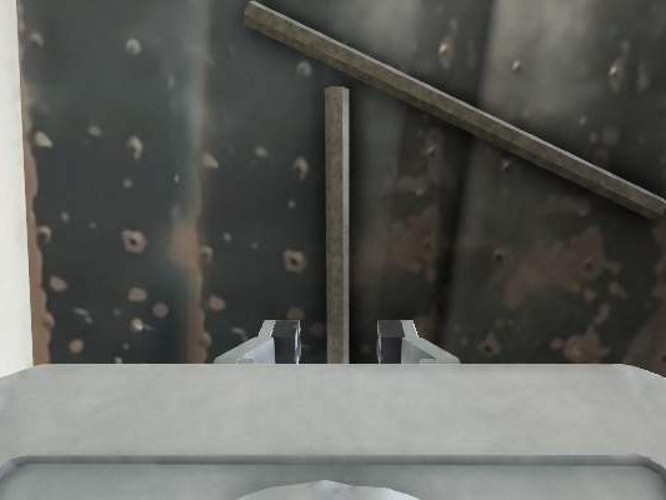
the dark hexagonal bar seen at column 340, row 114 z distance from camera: 0.178 meters
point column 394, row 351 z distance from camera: 0.164 meters
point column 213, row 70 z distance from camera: 0.187 meters
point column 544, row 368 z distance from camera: 0.125 meters
